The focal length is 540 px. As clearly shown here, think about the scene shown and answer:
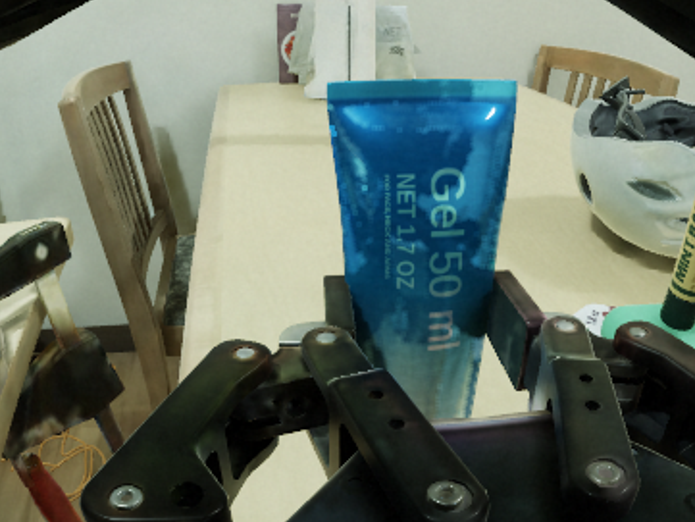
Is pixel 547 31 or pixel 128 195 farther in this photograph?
pixel 547 31

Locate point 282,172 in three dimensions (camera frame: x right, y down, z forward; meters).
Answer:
(-0.082, -0.110, 0.666)

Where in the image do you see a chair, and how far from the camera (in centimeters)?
[89, 87], 85.6 centimeters

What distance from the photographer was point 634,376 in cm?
11.9

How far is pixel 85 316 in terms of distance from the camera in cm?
147.4

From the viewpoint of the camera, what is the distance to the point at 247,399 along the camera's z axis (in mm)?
115

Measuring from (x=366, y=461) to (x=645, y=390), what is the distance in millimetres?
86

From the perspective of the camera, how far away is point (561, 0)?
1.305 m

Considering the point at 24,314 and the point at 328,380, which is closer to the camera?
the point at 328,380

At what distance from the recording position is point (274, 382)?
0.116m

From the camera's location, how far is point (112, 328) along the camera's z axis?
1505 millimetres

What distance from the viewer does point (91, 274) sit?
1416mm

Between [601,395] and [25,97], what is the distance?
142.9 cm

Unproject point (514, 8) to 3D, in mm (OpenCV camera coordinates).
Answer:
(455, -668, 1295)

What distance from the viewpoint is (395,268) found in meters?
0.151

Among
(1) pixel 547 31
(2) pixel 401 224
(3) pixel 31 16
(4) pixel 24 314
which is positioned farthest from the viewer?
(1) pixel 547 31

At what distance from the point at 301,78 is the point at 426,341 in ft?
3.734

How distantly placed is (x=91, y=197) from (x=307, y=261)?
0.460 metres
